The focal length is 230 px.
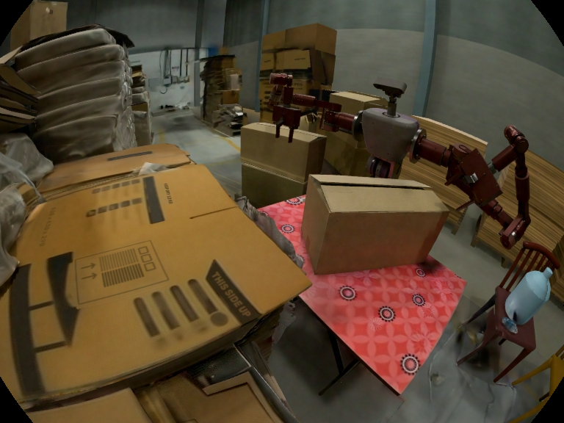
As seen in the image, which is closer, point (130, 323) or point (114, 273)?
point (130, 323)

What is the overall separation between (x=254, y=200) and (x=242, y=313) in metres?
1.28

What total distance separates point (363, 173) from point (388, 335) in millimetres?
1102

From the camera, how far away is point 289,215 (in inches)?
41.11

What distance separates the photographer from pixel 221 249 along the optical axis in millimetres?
525

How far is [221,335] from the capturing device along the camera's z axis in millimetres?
358

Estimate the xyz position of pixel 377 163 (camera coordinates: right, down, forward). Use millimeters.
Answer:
(506, -254, 1096)

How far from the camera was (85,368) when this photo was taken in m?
0.21

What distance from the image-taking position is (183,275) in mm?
438

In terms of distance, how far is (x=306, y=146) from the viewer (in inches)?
49.12

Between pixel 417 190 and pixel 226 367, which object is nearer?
pixel 226 367

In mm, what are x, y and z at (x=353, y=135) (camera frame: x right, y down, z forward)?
(370, -392, 1078)

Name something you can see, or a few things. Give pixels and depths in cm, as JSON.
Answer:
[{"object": "dark red chair", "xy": [500, 295], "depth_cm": 95.4}, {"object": "blue water jug", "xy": [520, 298], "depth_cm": 72.6}, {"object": "plain brown cardboard box", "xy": [382, 219], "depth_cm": 64.1}, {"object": "printed flat carton", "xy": [159, 241], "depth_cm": 49.2}, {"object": "large flat carton", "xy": [121, 159], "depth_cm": 88.8}]

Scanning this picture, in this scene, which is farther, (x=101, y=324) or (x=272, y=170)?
(x=272, y=170)

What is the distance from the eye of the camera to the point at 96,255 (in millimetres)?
396

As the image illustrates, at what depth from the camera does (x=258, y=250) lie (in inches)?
21.78

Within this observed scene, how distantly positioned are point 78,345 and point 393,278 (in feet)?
3.06

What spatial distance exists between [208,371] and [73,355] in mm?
337
